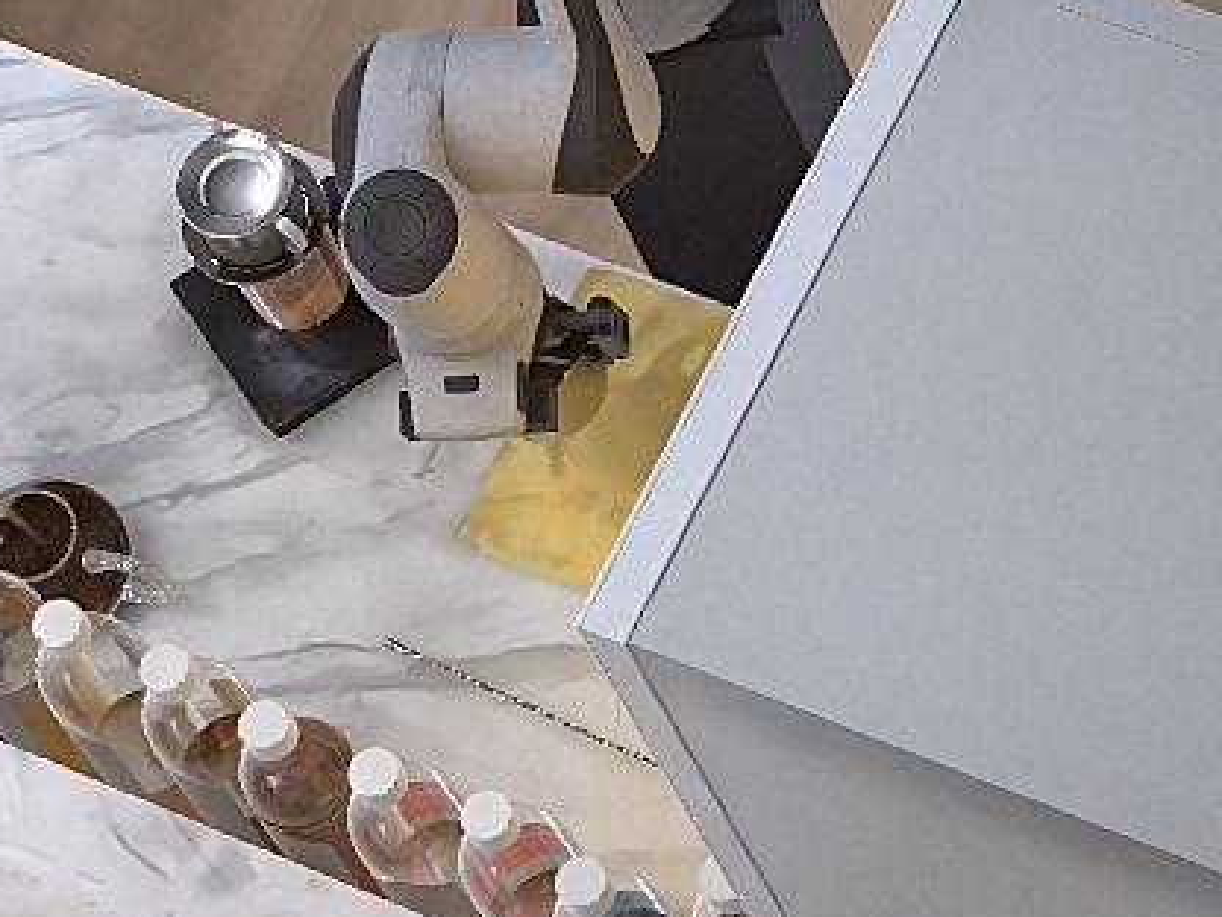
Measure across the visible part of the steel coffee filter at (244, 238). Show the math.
Physical size ~ 9.2 cm
Endpoints: (200, 267), (323, 188)
Apparent size = sqrt((323 - 200)**2 + (267 - 188)**2) = 146 px
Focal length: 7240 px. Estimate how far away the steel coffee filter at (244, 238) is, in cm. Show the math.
Distance from the camera = focal length * physical size / apparent size = 7240 * 9.2 / 146 = 456.2 cm
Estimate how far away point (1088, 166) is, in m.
3.69
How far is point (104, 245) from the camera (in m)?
4.69
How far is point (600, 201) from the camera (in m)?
5.55
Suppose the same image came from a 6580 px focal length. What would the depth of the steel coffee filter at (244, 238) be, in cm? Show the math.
Distance from the camera = focal length * physical size / apparent size = 6580 * 9.2 / 146 = 414.6 cm
